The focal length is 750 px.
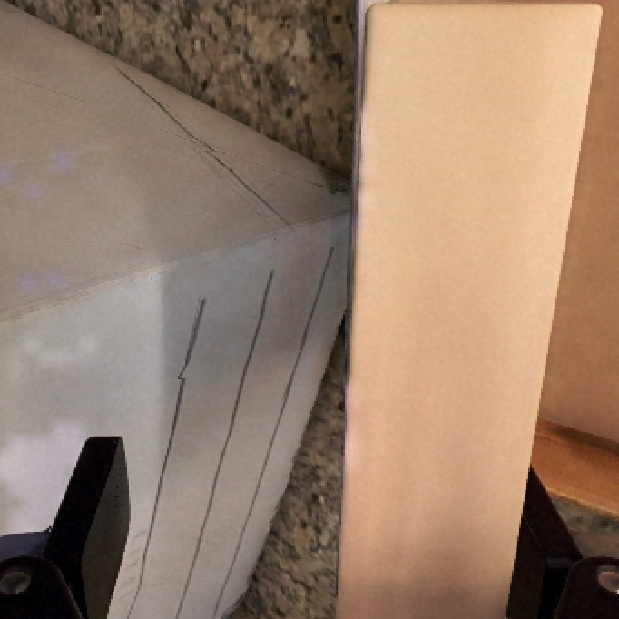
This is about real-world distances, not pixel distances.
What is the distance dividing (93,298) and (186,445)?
112mm

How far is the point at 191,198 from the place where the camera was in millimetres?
283

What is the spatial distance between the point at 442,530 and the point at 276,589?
39.7cm

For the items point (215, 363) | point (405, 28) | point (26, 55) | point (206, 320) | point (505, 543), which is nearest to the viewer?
point (405, 28)

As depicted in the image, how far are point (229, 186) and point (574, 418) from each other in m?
0.17

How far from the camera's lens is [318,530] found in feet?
1.44

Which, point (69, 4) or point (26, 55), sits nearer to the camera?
point (26, 55)

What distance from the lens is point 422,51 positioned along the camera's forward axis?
0.278ft

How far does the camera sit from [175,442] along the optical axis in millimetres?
302

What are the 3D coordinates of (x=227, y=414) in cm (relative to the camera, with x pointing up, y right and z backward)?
(-4.6, -3.6, -32.8)

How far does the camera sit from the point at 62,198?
253 mm

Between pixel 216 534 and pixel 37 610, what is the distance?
11.88 inches

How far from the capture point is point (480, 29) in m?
0.08

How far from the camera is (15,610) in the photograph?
0.322 feet

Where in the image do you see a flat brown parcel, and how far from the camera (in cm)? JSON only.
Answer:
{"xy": [485, 149], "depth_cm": 8.8}

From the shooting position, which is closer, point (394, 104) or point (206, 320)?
point (394, 104)

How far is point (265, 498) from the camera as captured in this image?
1.384ft

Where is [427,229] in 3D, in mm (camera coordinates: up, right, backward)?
(10, 14, -93)
